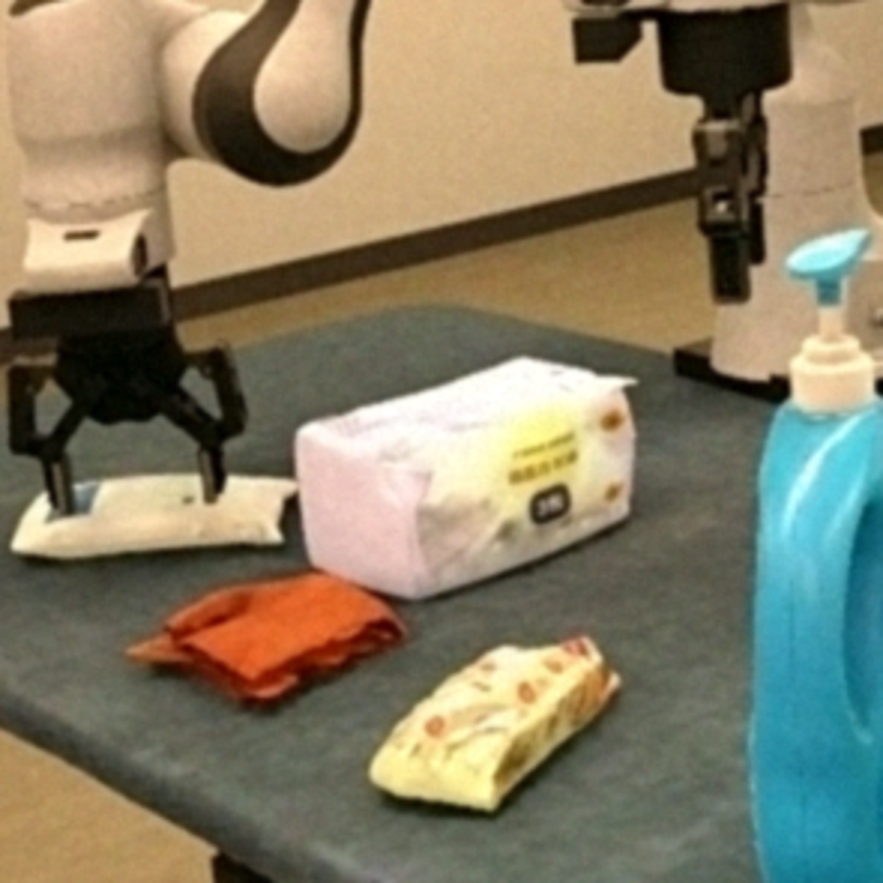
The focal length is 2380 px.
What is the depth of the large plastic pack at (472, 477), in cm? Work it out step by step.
True size ≈ 21.9 cm
Edges: (305, 529), (634, 428)
Size in pixels = √((634 - 305)² + (529 - 428)²) = 344 px
Depth = focal length · true size / size in pixels = 2380 · 21.9 / 344 = 151.5 cm
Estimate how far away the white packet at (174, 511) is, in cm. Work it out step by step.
True size ≈ 17.1 cm
Edges: (21, 522), (281, 504)
Size in pixels = √((281 - 21)² + (522 - 504)²) = 261 px
Depth = focal length · true size / size in pixels = 2380 · 17.1 / 261 = 155.9 cm
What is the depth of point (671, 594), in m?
1.43
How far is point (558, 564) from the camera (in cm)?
149.2
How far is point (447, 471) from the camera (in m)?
1.44
